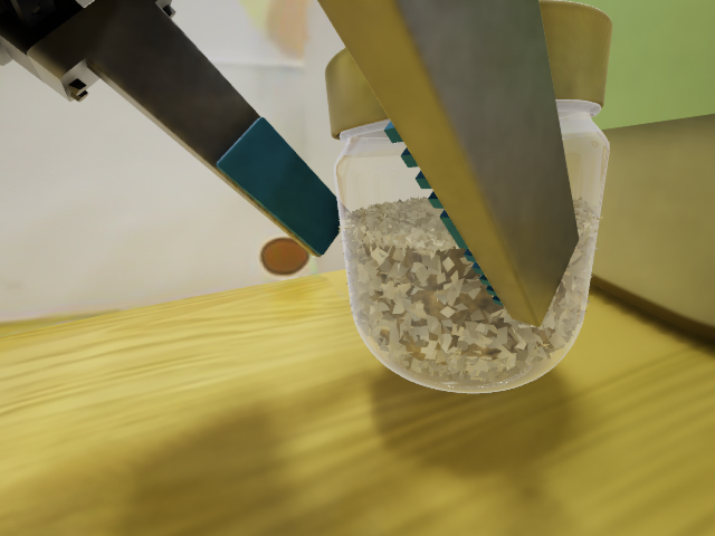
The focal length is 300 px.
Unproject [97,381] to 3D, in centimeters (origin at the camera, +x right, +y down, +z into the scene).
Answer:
(-13.7, 6.1, 17.7)

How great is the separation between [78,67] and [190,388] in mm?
136

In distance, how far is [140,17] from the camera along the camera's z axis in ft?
0.26

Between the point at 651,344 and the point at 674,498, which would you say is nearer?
the point at 674,498

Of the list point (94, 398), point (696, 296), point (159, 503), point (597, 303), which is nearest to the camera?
point (159, 503)

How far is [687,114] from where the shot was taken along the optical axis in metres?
0.11

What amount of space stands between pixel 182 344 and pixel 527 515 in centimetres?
20.1

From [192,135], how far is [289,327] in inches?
5.48

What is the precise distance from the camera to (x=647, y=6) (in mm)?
124

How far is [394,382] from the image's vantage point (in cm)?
14.2

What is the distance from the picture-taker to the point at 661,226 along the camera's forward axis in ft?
0.47

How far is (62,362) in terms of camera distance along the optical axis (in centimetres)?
20.2

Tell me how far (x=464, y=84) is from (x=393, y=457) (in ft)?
0.38

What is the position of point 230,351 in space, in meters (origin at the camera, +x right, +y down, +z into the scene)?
(-0.073, 0.049, 0.188)

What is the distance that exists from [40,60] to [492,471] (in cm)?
16.0

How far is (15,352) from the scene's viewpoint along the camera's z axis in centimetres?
22.4

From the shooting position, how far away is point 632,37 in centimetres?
13.2

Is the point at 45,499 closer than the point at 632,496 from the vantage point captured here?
No

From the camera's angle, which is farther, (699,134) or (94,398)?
(94,398)

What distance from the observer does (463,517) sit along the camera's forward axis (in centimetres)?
8.4

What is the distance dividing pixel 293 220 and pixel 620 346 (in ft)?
0.56

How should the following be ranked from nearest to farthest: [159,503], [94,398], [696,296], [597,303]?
1. [159,503]
2. [696,296]
3. [94,398]
4. [597,303]

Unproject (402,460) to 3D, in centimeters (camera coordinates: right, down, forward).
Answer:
(1.7, 6.7, 10.4)
